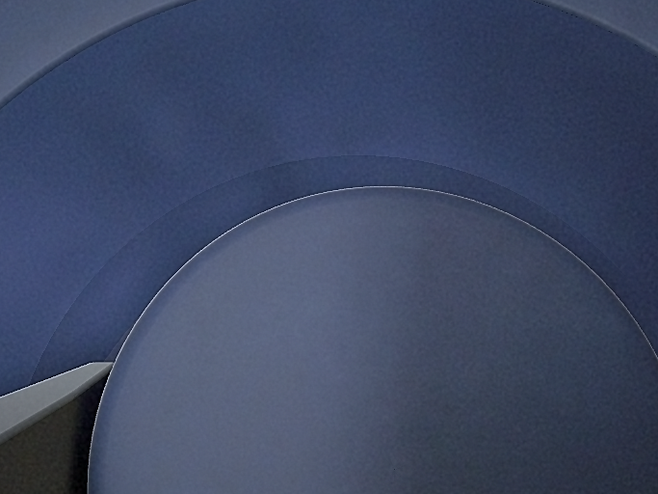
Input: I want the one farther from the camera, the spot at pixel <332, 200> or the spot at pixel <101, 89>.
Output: the spot at pixel <101, 89>
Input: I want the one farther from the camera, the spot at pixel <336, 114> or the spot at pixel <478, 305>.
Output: the spot at pixel <336, 114>
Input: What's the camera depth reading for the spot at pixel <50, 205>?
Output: around 101 millimeters
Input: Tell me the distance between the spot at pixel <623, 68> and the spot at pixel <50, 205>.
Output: around 59 millimeters
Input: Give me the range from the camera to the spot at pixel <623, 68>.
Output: around 100 millimeters
